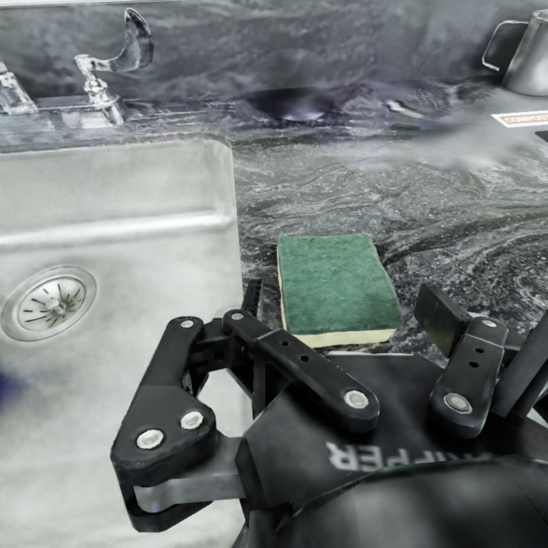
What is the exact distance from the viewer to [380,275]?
19.0cm

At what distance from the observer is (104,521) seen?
0.783 feet

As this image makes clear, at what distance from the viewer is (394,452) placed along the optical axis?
0.215ft

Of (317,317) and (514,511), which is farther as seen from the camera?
(317,317)

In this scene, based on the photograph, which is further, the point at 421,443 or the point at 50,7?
the point at 50,7

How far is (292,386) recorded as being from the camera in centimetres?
8.4

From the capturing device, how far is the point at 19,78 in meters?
0.383

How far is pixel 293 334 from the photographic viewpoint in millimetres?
165

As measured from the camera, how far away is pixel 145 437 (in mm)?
65

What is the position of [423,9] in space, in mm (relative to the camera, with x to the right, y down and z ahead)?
(201, -356, 382)

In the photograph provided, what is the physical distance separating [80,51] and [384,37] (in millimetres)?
410

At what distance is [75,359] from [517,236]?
0.462 m

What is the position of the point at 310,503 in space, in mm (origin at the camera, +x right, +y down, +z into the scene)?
(6, 37, 46)

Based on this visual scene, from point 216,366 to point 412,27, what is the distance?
521 mm

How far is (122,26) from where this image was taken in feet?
1.167

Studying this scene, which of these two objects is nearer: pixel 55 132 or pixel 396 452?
pixel 396 452
